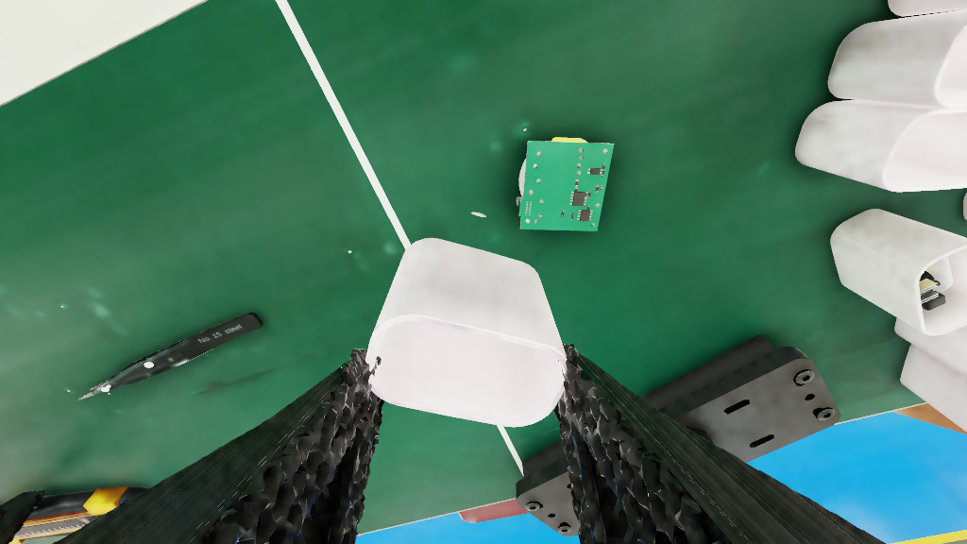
Gripper-to-green circuit board @ (565,181) alignment offset, please.
(a) right: 0.04 meters and up: 0.03 meters
(b) right: 0.04 meters and down: 0.03 meters
(c) left: 0.04 meters and up: 0.03 meters
(d) left: 0.04 meters and down: 0.03 meters
a
remaining end effector advance to the green circuit board @ (565,181)?
(a) 0.08 meters
(b) 0.06 meters
a
side-to-side offset of the black tweezers from fingertips
(a) left: 0.14 meters
(b) right: 0.14 meters
a
how far ahead along the gripper direction is the black tweezers
(a) 0.01 meters
(b) 0.10 meters
(c) 0.03 meters
(d) 0.05 meters
b
